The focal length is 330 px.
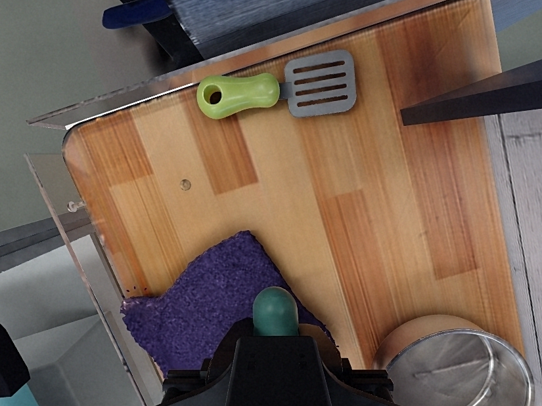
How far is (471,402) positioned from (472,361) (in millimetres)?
33

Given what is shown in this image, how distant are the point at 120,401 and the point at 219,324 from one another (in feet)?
1.445

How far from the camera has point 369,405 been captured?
0.383 feet

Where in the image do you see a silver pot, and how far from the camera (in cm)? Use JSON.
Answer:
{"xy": [462, 392], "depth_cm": 22.4}

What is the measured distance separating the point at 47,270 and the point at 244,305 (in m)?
0.511

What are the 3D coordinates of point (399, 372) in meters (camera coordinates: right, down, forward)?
(0.090, 0.119, 0.221)

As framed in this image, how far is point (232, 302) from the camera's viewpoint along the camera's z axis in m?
0.201

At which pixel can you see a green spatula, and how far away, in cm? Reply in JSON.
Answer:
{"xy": [250, 96], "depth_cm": 18.0}

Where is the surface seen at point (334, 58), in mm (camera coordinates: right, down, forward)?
(35, -80, 187)

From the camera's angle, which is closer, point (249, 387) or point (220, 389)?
point (249, 387)

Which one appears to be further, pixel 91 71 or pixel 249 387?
pixel 91 71

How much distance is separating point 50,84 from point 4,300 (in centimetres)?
44.0

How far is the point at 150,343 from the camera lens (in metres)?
0.201

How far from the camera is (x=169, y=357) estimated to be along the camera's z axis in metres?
0.203

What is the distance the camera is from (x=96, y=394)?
46.1cm

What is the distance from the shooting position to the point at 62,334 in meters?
0.518

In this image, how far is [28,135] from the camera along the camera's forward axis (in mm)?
710

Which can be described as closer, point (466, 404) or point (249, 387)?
point (249, 387)

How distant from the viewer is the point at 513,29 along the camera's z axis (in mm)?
683
